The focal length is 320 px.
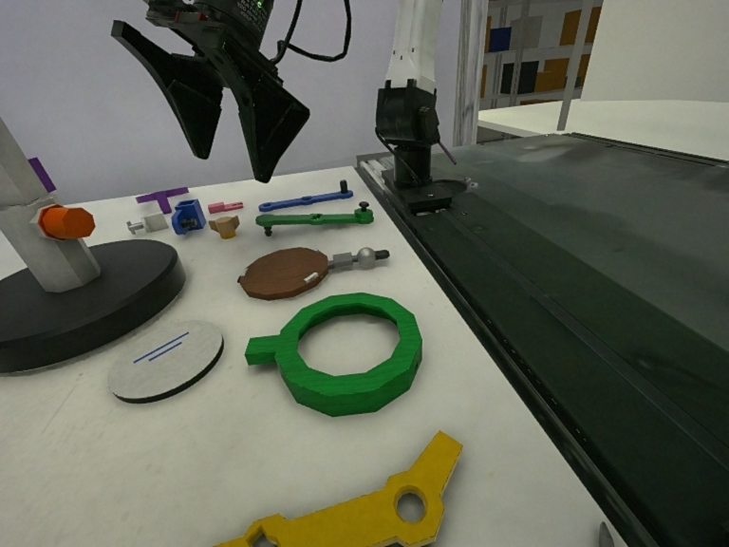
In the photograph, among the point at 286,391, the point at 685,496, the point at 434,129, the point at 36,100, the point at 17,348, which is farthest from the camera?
the point at 36,100

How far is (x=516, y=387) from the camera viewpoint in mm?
230

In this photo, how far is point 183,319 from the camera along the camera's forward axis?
31.3 centimetres

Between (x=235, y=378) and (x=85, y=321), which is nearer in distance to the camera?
(x=235, y=378)

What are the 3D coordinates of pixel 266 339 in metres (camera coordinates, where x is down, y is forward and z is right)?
(0.050, 0.246, -0.075)

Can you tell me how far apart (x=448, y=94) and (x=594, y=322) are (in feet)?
2.319

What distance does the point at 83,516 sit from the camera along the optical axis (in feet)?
0.568

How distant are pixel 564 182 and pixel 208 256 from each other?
569 millimetres

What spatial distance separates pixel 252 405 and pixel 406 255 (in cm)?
23.1

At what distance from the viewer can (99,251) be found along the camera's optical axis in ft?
1.259

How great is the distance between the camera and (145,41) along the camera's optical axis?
11.24 inches

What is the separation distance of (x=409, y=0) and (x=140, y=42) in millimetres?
337

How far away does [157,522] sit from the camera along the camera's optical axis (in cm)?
16.7

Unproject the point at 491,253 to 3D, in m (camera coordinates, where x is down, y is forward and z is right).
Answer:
(-0.023, 0.372, 0.145)

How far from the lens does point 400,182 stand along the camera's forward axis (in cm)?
54.2

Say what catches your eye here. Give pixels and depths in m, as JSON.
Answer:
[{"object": "bezel", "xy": [274, 348], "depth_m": 0.238}, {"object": "yellow bar", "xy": [314, 528], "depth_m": 0.150}, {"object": "green bar", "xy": [263, 219], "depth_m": 0.442}]

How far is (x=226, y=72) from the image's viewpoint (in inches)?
9.41

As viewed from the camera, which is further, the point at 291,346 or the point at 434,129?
the point at 434,129
